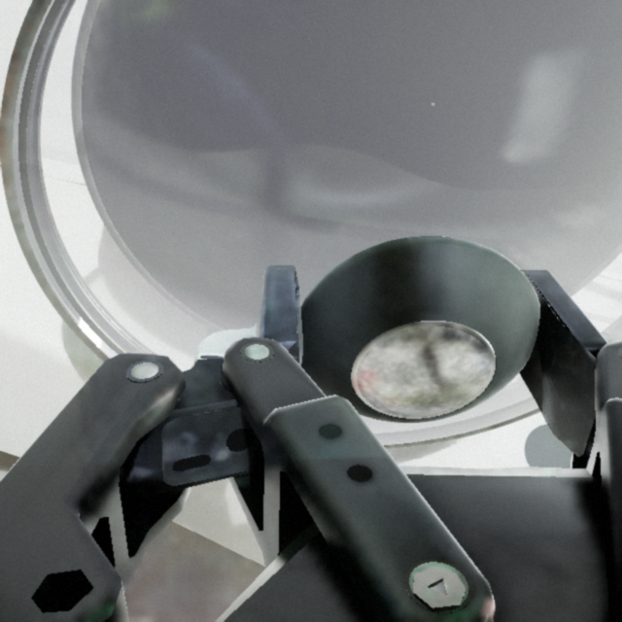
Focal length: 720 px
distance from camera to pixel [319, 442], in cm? 9.3 cm
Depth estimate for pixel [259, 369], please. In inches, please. 4.6 in
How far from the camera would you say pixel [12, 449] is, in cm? 36.1 cm
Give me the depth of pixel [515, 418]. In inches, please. 9.4 in
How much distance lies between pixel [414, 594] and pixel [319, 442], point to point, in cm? 2.6 cm
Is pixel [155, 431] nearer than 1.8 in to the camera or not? No
